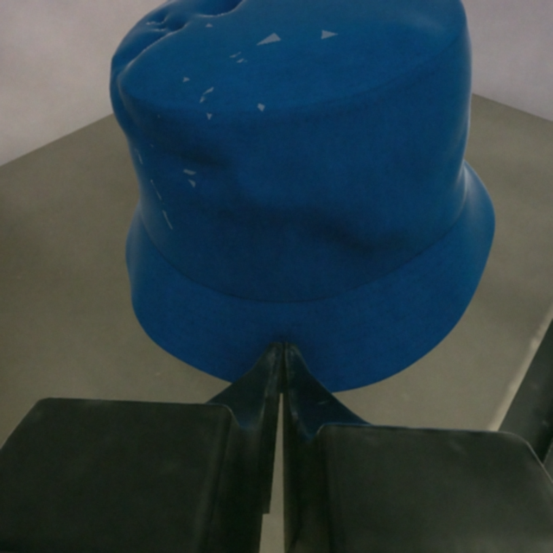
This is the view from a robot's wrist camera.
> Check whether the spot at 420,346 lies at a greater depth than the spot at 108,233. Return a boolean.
false
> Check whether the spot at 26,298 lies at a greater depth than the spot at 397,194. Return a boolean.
true
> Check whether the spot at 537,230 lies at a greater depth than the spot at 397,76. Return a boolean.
true
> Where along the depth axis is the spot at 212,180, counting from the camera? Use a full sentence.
From the viewpoint of this photo, the spot at 212,180 is 4.2 inches away.
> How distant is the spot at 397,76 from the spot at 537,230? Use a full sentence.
The spot at 537,230 and the spot at 397,76 sit about 17.0 inches from each other.
